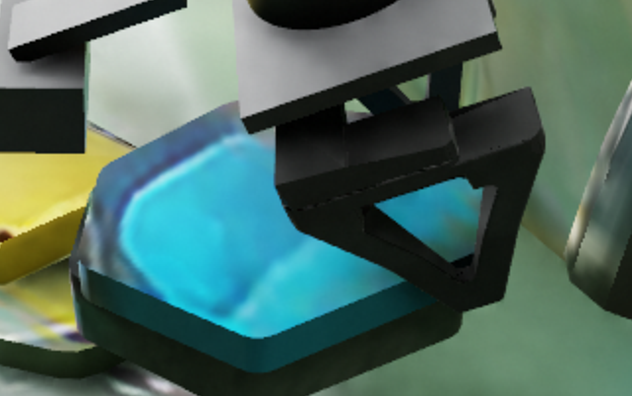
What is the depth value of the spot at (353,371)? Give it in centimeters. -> 46.3 centimetres.
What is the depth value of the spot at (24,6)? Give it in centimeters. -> 42.4 centimetres.
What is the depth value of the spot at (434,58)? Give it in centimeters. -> 37.4 centimetres.
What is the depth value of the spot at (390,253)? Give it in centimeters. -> 42.0 centimetres.
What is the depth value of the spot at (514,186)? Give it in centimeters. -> 40.0 centimetres.
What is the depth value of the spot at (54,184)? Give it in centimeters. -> 56.5 centimetres.
